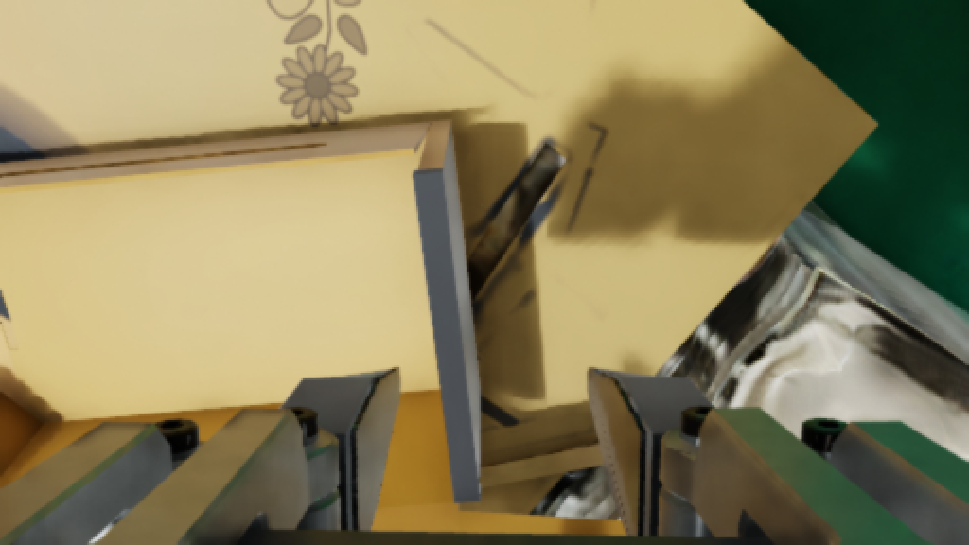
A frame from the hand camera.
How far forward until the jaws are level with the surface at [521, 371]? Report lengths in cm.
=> 11.1 cm
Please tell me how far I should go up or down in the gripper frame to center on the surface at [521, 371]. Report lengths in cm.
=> 2.8 cm down
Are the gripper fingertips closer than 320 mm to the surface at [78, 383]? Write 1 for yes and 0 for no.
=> 1
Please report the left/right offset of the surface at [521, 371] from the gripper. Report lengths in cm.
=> 1.0 cm to the right
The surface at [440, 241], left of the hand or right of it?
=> left
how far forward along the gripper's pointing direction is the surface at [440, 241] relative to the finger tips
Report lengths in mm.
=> 37 mm
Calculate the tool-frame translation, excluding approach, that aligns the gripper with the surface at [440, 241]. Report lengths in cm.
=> 1.2 cm to the left; 2.3 cm up
